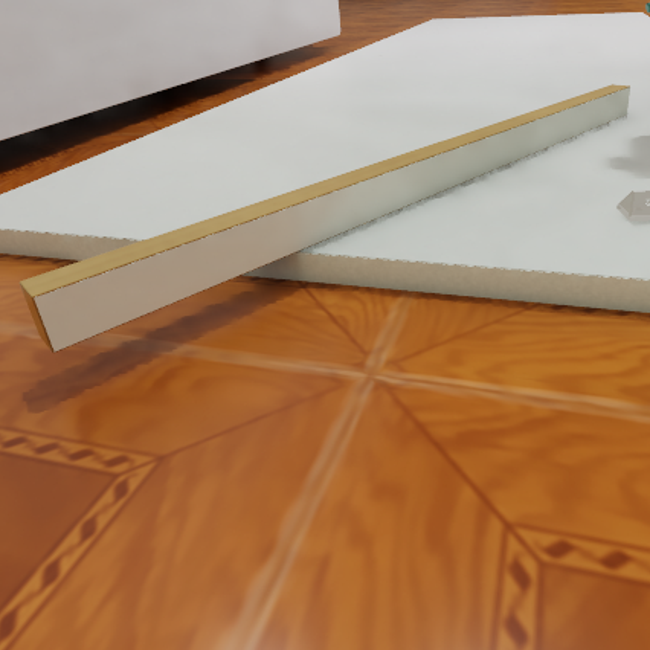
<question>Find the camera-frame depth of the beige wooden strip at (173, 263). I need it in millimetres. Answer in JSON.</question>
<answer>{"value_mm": 295}</answer>
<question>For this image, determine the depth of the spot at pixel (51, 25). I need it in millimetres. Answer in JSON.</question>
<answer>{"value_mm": 639}</answer>
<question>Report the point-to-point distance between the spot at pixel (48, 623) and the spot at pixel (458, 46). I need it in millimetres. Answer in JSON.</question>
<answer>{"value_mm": 1212}</answer>
